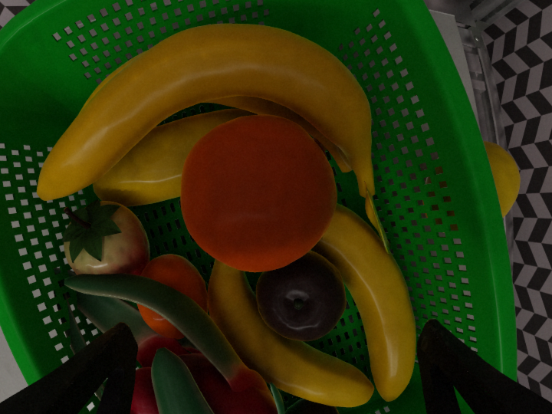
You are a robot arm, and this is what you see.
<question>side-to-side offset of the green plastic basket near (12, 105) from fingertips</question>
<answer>left 6.3 inches</answer>
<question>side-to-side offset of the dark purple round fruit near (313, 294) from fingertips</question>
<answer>right 0.7 inches</answer>
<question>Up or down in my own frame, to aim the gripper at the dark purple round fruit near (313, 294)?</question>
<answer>down</answer>
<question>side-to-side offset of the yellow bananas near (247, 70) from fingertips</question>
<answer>left 0.5 inches</answer>
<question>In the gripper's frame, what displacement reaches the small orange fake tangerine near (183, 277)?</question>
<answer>left 2.2 inches, down 1.3 inches, forward 2.8 inches</answer>
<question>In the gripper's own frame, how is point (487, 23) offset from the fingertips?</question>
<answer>right 8.7 inches, up 5.7 inches, forward 10.3 inches</answer>
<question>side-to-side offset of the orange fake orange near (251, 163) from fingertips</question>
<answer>left 0.4 inches</answer>
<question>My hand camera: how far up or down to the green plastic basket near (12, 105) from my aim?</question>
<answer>up 3.0 inches</answer>
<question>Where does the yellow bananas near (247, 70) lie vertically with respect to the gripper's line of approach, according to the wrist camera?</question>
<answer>up 2.9 inches</answer>
